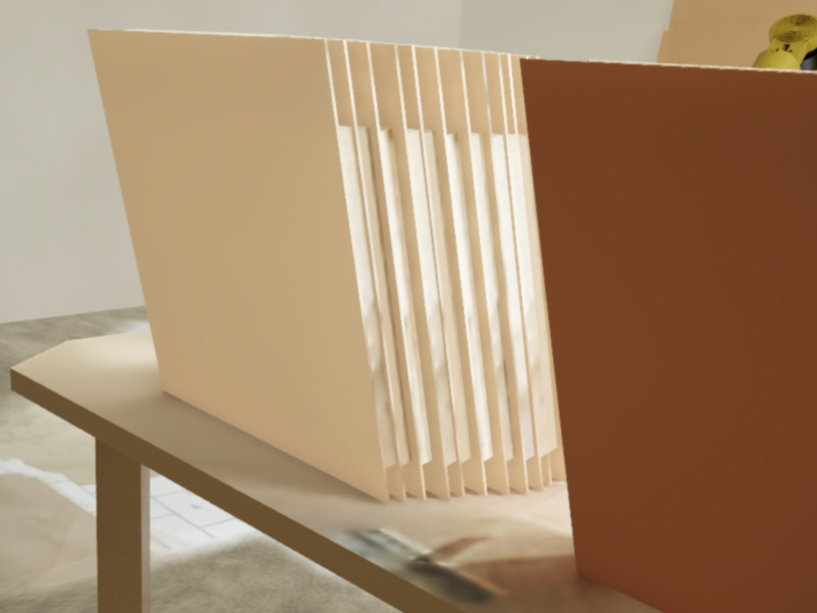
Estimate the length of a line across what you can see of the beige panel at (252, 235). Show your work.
Physical size ≈ 44.9 cm
Opposite edges: (209, 32), (300, 459)
Apparent size = √((300 - 209)² + (459 - 32)²) = 437 px
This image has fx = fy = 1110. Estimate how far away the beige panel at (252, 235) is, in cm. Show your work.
Depth = focal length · physical size / apparent size = 1110 · 44.9 / 437 = 114.0 cm
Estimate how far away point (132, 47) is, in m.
1.174
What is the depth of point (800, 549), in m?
0.765
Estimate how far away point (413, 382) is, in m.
1.057
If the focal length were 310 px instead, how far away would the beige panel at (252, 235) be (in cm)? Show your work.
Depth = focal length · physical size / apparent size = 310 · 44.9 / 437 = 31.9 cm
